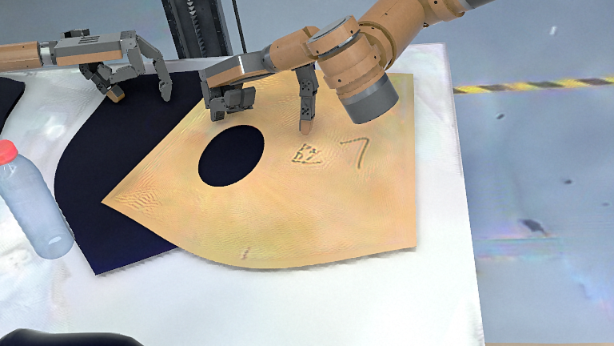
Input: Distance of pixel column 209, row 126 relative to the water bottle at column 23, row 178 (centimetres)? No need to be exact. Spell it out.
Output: forty centimetres
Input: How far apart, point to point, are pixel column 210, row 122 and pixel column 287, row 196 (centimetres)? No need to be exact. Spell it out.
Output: twenty-seven centimetres
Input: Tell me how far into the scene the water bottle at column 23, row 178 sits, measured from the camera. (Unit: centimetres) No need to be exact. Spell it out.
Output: one hundred two centimetres
